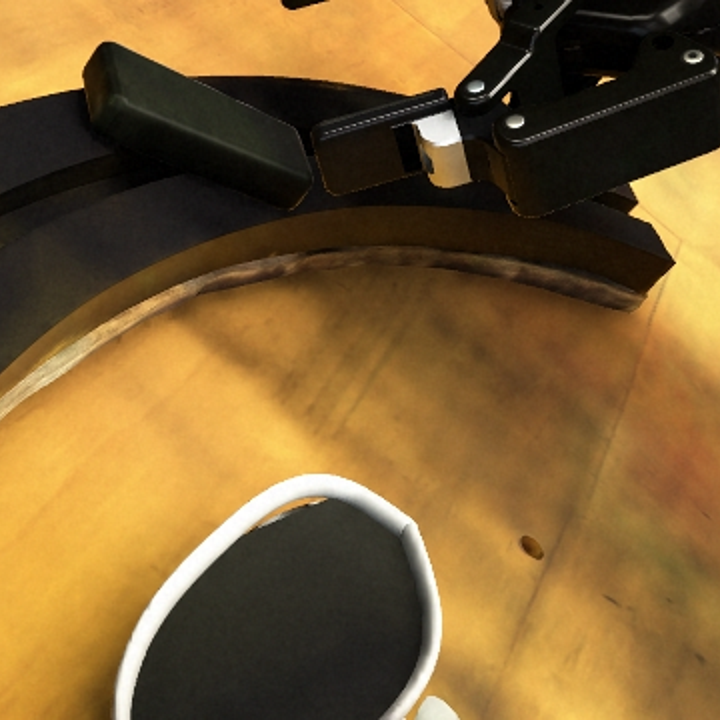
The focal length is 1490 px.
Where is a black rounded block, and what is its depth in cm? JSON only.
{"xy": [273, 151], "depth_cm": 44.9}
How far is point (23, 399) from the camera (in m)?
0.38
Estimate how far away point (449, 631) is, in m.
0.42
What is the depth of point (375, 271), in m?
0.53
